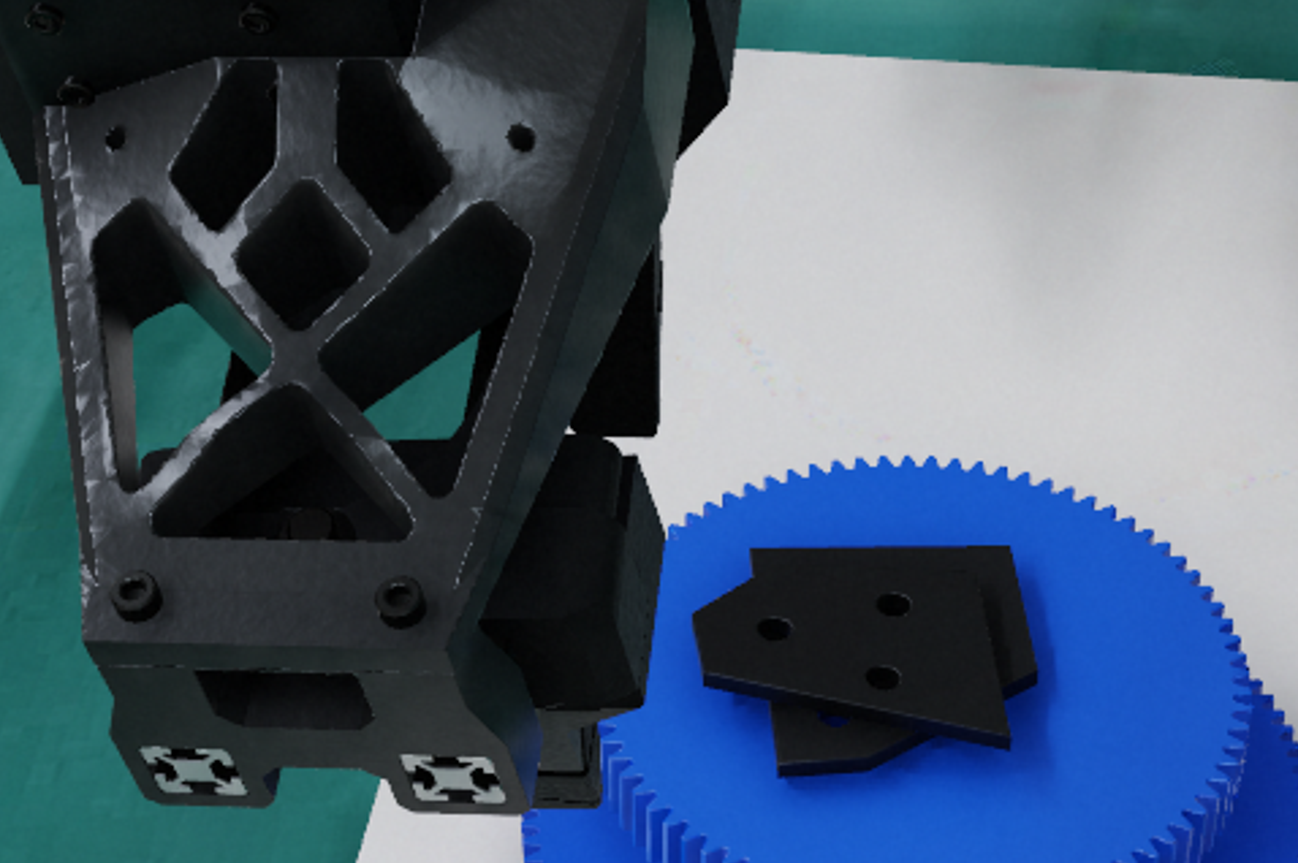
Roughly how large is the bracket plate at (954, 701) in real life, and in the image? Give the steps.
Physical size ≈ 5.3 cm
Edges: (708, 602), (995, 662)
Size in the image = √((995 - 708)² + (662 - 602)²) = 293 px
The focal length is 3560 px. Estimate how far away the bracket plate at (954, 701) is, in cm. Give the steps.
Depth = focal length × physical size / size in the image = 3560 × 5.3 / 293 = 64.4 cm
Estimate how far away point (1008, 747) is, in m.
0.622
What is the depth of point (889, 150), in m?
0.856
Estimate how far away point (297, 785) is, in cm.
72.1
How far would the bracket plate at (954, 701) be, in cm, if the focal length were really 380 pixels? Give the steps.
Depth = focal length × physical size / size in the image = 380 × 5.3 / 293 = 6.9 cm
